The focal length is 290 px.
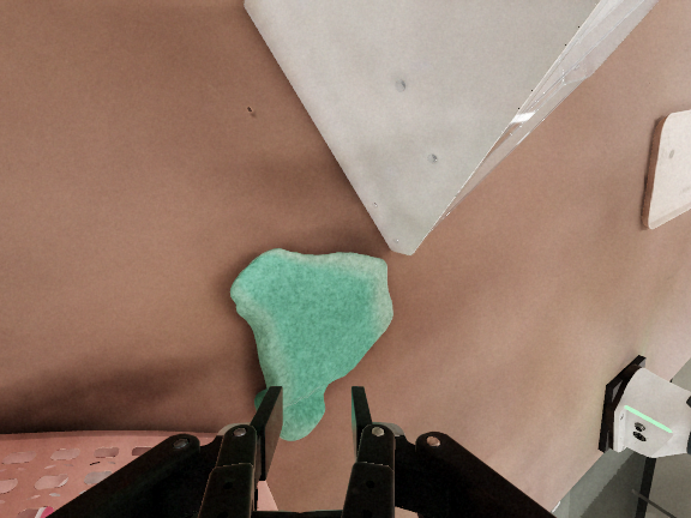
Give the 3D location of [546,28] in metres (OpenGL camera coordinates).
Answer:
(0.064, 0.075, -0.095)

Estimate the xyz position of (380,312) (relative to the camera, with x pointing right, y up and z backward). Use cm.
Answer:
(3.3, -5.4, -28.8)

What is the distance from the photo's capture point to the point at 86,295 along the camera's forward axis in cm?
18.8

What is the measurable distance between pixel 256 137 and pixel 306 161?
4.5cm

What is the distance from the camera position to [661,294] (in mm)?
766

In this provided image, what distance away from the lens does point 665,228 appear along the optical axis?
68.8 centimetres

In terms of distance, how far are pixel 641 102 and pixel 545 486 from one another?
781 mm

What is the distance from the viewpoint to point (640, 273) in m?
0.667

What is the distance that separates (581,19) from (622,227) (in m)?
0.671

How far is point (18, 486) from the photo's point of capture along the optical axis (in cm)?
14.7

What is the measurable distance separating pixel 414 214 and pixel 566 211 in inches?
15.03

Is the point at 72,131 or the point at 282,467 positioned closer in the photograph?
the point at 72,131

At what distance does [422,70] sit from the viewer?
5.36 inches

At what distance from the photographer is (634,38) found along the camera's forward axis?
464 millimetres

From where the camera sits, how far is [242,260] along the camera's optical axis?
0.768ft

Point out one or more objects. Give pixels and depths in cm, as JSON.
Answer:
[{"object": "beige tray", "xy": [684, 133], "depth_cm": 62.4}, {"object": "green cloth", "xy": [298, 332], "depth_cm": 24.1}]

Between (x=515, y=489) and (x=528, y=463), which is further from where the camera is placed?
(x=528, y=463)
